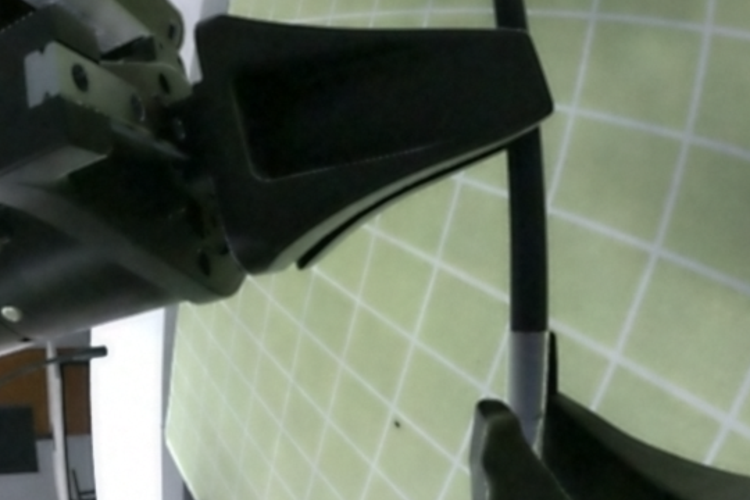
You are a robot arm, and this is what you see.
* **sensor-to-black pen at (529, 182) distance:** 10.8 cm
